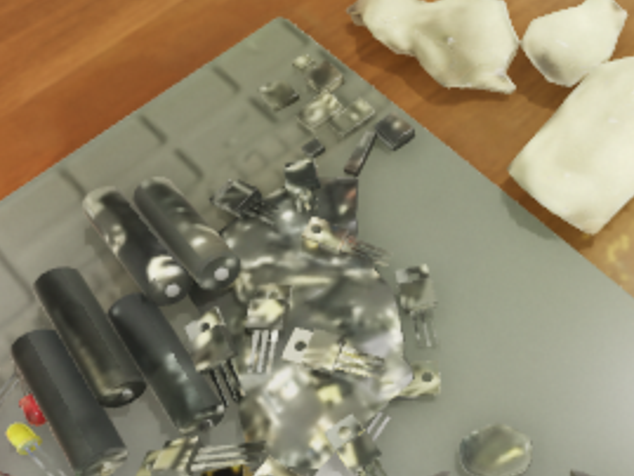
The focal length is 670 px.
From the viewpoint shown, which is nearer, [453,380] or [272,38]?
[453,380]

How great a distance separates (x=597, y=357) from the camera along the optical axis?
0.187 meters

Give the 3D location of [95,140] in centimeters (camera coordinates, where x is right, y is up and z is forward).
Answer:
(-7.3, 3.2, 26.9)

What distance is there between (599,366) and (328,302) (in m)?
0.085

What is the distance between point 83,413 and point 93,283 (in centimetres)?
5.0

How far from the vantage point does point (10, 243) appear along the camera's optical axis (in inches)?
9.93

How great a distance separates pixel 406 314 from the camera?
20.8 cm

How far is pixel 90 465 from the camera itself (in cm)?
19.4

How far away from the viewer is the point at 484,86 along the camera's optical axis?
0.250 metres

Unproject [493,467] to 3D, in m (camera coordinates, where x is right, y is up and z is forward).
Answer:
(0.048, -0.063, 0.172)

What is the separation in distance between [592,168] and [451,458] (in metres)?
0.102

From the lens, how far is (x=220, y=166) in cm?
25.2

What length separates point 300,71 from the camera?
267 millimetres

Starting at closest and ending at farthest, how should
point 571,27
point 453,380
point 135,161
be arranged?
point 453,380, point 571,27, point 135,161

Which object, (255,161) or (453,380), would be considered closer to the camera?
(453,380)

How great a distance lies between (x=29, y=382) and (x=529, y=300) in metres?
0.146

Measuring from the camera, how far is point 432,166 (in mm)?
235
